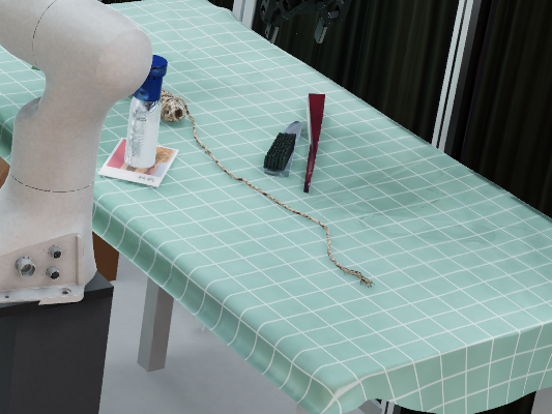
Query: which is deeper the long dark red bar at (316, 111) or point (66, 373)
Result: long dark red bar at (316, 111)
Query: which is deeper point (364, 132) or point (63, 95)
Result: point (364, 132)
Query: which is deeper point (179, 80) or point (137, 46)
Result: point (179, 80)
